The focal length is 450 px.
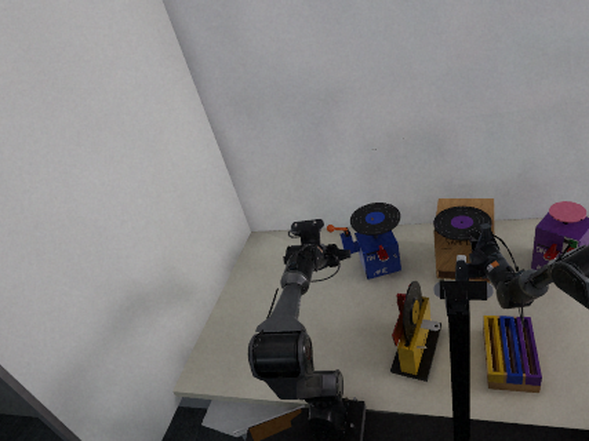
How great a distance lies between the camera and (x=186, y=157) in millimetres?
1350

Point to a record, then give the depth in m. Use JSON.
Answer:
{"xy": [443, 225], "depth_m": 1.232}

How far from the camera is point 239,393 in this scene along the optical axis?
120.2 centimetres

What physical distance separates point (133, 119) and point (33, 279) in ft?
1.517

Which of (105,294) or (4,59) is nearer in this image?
(4,59)

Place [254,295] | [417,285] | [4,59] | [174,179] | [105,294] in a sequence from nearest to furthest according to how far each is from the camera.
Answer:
[4,59], [105,294], [417,285], [174,179], [254,295]

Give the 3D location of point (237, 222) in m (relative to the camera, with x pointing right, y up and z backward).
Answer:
(-0.207, -0.008, -1.651)

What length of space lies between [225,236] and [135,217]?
462 millimetres

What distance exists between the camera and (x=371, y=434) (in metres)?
1.036

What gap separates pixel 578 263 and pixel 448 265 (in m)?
0.568

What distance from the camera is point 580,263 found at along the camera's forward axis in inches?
28.88

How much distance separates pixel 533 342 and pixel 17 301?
43.11 inches

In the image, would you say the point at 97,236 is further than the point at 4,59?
Yes

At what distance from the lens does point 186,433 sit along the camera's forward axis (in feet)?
6.498

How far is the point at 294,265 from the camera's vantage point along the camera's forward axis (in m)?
0.872

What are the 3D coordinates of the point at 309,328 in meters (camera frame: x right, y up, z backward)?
(0.044, -0.316, -1.316)

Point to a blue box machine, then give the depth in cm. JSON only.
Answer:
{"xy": [378, 258], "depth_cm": 136.3}

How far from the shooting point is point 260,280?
152.6cm

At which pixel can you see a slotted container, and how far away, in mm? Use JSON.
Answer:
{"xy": [511, 356], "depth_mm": 1095}

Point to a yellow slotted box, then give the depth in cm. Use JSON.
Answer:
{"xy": [424, 339], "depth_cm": 115.4}

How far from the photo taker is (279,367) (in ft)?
2.377
